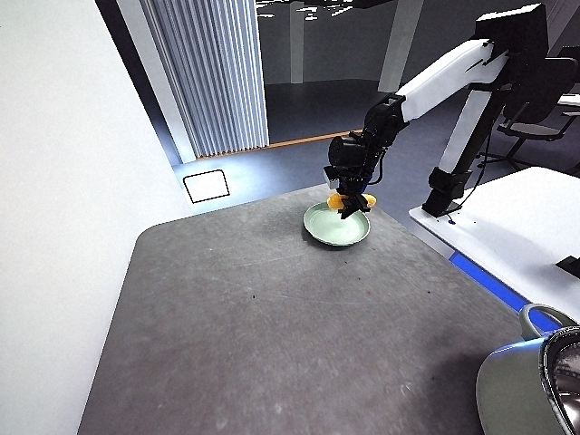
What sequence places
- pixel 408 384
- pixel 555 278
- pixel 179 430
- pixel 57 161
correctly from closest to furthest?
1. pixel 179 430
2. pixel 408 384
3. pixel 57 161
4. pixel 555 278

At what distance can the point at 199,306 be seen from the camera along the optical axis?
398 mm

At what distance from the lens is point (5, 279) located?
0.241 m

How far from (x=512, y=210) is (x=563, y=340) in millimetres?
549

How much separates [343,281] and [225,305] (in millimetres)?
272

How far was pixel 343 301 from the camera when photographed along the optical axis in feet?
1.314

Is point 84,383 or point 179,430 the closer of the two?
point 179,430

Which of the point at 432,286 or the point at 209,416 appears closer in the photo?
the point at 209,416

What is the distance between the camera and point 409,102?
13.74 inches

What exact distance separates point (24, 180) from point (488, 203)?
45.17 inches

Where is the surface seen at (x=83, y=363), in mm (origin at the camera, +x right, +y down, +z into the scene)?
(-343, 243, 309)

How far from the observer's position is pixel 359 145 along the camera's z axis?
37.8 centimetres

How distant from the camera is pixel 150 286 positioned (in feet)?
1.434

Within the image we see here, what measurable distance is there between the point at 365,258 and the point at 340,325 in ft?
0.617

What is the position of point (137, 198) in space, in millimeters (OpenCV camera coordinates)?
(-540, -66, 656)

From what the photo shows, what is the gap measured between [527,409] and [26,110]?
0.850 metres

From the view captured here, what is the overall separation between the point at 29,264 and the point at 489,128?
0.888 m

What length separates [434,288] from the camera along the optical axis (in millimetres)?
418

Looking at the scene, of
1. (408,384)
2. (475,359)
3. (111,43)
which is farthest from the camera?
(111,43)

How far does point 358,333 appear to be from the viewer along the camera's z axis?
35.3 centimetres

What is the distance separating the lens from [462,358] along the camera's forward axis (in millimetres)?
320

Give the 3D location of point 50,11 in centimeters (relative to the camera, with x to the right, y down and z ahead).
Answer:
(-62.1, -53.4, 48.1)

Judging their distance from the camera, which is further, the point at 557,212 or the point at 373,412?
the point at 557,212
